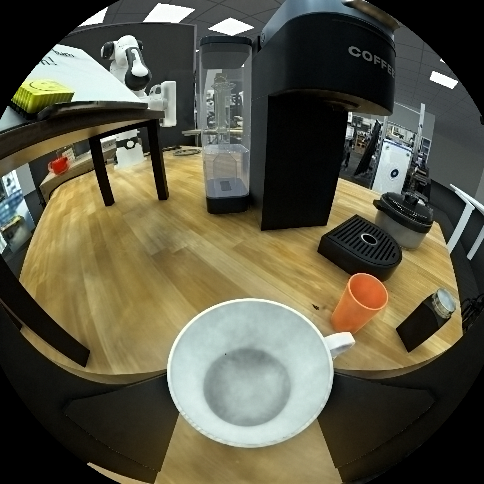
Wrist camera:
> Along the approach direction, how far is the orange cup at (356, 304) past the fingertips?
Approx. 33 millimeters
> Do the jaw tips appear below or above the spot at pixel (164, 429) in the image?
Above
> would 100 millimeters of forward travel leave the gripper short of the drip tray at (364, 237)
Yes
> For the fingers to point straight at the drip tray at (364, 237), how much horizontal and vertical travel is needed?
208 millimeters right, 43 millimeters up
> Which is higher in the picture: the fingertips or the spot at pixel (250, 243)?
The spot at pixel (250, 243)
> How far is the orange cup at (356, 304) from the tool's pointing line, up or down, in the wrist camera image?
25 millimeters up
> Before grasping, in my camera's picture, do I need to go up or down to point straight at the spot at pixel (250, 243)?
Up
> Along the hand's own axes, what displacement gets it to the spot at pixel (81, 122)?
149 millimeters left, 183 millimeters up, 48 millimeters forward
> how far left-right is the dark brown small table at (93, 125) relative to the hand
150 millimeters left
